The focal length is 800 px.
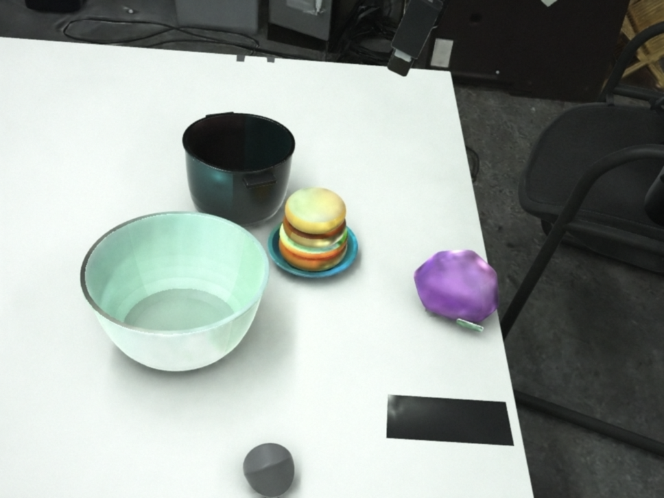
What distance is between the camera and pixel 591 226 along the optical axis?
1.404 m

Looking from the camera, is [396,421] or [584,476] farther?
[584,476]

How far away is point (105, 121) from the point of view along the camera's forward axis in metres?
1.004

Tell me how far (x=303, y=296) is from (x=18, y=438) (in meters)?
0.290

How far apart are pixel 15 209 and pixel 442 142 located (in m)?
0.520

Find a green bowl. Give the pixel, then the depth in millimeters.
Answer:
(165,312), 757 millimeters

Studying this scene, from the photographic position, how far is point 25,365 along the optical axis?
0.701 meters

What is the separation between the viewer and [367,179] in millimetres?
949

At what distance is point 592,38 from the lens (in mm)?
2571

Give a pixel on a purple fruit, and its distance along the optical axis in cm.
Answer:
(459, 279), 74.6 cm

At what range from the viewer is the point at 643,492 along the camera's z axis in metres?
1.569

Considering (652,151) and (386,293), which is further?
(652,151)

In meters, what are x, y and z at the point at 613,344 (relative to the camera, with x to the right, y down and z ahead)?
(0.661, 0.225, 1.869)

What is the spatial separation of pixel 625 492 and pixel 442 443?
3.500 ft

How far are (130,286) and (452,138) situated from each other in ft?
1.574

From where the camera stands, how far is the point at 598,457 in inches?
63.94

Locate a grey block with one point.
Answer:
(270, 475)

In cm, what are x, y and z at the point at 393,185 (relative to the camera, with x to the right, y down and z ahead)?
(7.3, -7.5, 94.3)

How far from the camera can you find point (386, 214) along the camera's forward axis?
35.43 inches

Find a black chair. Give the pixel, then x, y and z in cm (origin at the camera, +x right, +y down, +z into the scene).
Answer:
(574, 175), at (48.3, -14.6, 158.2)

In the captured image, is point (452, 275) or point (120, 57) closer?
point (452, 275)

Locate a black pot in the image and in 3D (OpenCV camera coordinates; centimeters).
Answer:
(231, 163), at (-11.7, -9.9, 92.1)
